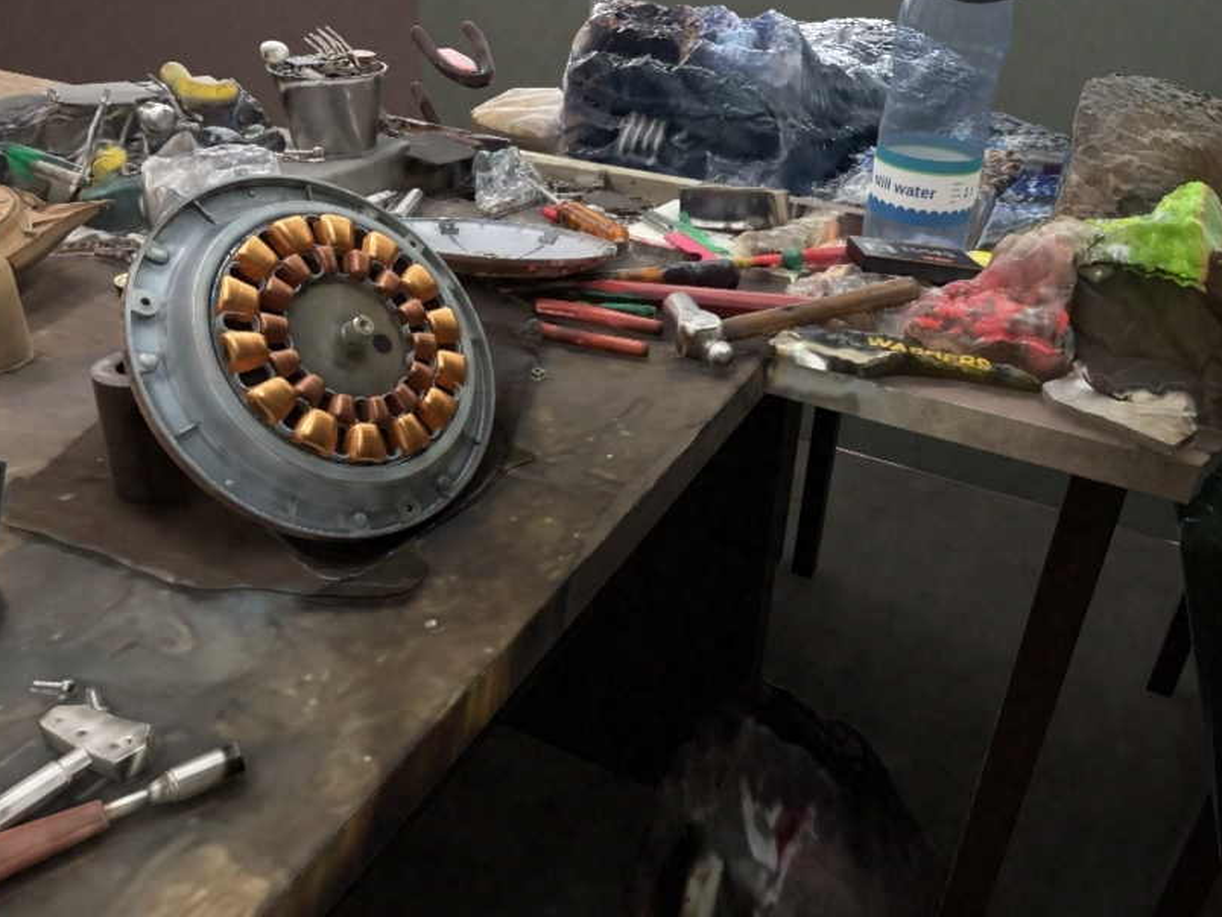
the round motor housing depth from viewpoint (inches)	21
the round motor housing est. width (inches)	8
